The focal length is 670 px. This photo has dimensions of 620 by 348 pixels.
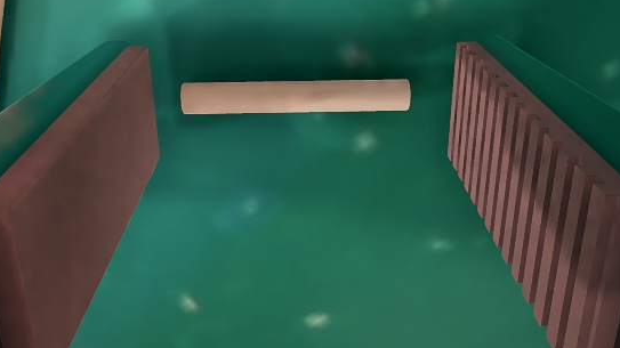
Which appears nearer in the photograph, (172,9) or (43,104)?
(43,104)

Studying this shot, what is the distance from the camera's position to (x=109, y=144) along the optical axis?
0.270 ft

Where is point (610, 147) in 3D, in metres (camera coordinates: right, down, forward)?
(0.028, -0.002, 0.063)

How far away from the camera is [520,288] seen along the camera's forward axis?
133 mm

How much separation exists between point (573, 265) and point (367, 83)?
0.184ft

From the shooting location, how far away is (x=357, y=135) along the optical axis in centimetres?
11.9

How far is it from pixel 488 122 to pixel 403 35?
3.0 cm

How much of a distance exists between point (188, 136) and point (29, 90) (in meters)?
0.028

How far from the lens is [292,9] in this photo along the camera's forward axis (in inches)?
4.32

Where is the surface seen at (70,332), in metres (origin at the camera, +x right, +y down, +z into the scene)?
(-0.024, 0.016, 0.068)

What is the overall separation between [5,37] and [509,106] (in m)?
0.082

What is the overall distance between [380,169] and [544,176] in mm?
55

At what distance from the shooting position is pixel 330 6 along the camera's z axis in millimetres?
110

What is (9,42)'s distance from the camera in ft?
0.364

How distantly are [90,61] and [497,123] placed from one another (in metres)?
0.056

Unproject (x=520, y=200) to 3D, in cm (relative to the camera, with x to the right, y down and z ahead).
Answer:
(2.4, 0.3, 7.8)

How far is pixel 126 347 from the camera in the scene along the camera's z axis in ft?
0.451

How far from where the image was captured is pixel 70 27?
0.110 meters

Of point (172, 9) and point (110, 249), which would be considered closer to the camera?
point (110, 249)

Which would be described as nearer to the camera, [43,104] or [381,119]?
[43,104]

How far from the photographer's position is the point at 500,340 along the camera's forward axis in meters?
0.139

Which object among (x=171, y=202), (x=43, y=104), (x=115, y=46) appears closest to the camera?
(x=43, y=104)

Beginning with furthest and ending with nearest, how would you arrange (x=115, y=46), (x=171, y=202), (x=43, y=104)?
(x=171, y=202), (x=115, y=46), (x=43, y=104)
